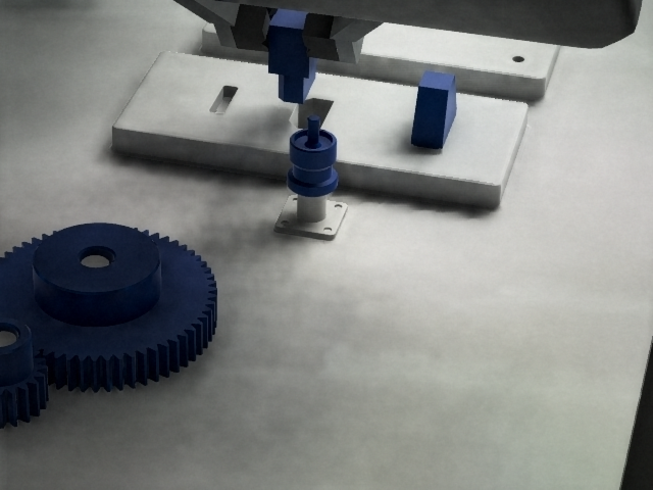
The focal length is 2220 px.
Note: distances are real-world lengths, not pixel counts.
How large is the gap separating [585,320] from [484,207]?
0.193ft

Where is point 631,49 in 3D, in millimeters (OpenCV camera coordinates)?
(99, -63, 720)

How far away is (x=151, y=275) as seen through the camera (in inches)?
22.44

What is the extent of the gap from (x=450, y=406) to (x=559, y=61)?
18.6 cm

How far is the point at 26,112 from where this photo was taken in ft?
2.220

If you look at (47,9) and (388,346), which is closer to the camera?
(388,346)

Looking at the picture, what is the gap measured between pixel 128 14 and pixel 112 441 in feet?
0.734

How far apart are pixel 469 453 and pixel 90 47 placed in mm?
231

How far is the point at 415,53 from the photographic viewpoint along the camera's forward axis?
2.288 ft

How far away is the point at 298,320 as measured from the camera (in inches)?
23.23

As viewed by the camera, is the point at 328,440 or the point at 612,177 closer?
the point at 328,440

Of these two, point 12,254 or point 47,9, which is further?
point 47,9

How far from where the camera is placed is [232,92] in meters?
0.678

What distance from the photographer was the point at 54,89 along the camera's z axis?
689 mm

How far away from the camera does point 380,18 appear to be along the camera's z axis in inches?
23.18

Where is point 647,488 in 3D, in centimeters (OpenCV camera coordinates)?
(7.9, 6.0, 54.6)

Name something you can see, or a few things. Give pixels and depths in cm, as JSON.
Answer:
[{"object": "large blue round gear", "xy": [135, 315], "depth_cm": 57.1}, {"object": "small blue block", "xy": [436, 91], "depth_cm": 64.4}]

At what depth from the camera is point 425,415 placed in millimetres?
557
